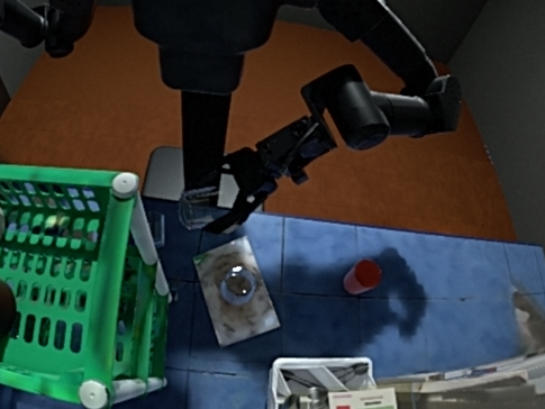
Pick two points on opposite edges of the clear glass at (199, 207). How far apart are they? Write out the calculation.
Physical size ≈ 9.4 cm
Edges: (178, 212), (226, 203)
Size in the image = sqrt((226 - 178)^2 + (212 - 203)^2) = 49 px
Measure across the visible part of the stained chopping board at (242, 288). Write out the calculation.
Physical size ≈ 13.8 cm
Edges: (206, 302), (262, 281)
Size in the image = sqrt((262 - 206)^2 + (302 - 281)^2) = 60 px
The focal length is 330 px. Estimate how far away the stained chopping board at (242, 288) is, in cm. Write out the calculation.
Depth = focal length * physical size / size in the image = 330 * 13.8 / 60 = 75.9 cm
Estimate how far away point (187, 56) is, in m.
0.598
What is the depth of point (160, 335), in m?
0.595
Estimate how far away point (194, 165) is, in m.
1.226
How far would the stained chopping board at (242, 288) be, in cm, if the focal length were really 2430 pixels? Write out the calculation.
Depth = focal length * physical size / size in the image = 2430 * 13.8 / 60 = 558.9 cm
